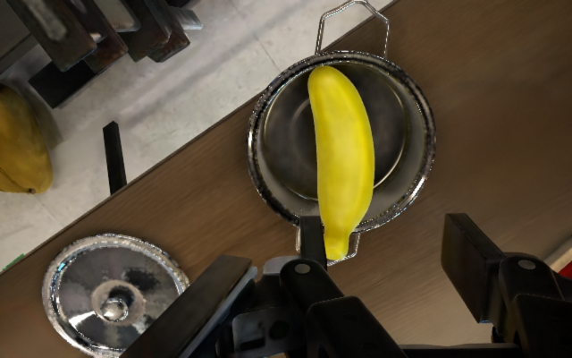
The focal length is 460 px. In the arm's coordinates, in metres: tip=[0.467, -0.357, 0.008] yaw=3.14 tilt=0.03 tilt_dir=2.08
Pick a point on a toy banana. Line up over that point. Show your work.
Toy banana: pixel (341, 111)
Spot straight below the gripper: (351, 174)
Gap right in the image ≈ -0.004 m
Gap up in the image ≈ 0.032 m
Image right, in the arm's axes = (cos(yaw), sin(yaw)) = (cos(3.14), sin(3.14)) = (-1.000, 0.002)
Image up, in the arm's axes = (-sin(yaw), cos(yaw)) = (-0.002, -1.000)
Move = gap right * image right + gap up * image up = -0.004 * (-1.000, 0.002) + 0.032 * (-0.002, -1.000) = (0.004, -0.032) m
Target = tip + move = (0.467, -0.357) + (0.004, -0.032) = (0.471, -0.389) m
Length of the move = sqrt(0.004^2 + (-0.032)^2) = 0.032 m
Already lined up (within 0.02 m)? 0.032 >= 0.02, so no
